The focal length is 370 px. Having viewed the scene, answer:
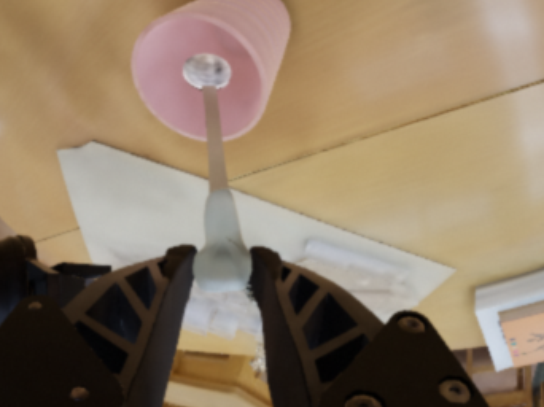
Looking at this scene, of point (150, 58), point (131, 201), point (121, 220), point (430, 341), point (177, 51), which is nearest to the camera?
point (430, 341)

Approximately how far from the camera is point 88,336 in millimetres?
63

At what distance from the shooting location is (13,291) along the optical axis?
0.151 m

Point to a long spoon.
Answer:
[228,248]

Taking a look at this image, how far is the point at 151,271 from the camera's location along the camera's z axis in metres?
0.090

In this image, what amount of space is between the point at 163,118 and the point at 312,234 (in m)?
0.243

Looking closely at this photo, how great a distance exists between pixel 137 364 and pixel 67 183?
49.8 cm

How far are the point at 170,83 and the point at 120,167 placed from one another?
22.8 centimetres

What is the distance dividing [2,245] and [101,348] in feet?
0.502

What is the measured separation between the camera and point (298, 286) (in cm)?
9.8

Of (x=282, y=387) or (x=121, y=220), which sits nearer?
(x=282, y=387)

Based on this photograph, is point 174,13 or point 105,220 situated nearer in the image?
point 174,13

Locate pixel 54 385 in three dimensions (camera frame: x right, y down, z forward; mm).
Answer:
(-28, 25, 39)

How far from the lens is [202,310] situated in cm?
57.2

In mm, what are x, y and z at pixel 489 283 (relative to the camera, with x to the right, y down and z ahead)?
(268, 100, 399)

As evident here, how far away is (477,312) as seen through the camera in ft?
1.283

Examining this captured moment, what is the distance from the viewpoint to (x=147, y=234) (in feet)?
1.663

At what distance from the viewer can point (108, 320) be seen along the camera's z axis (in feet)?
0.252
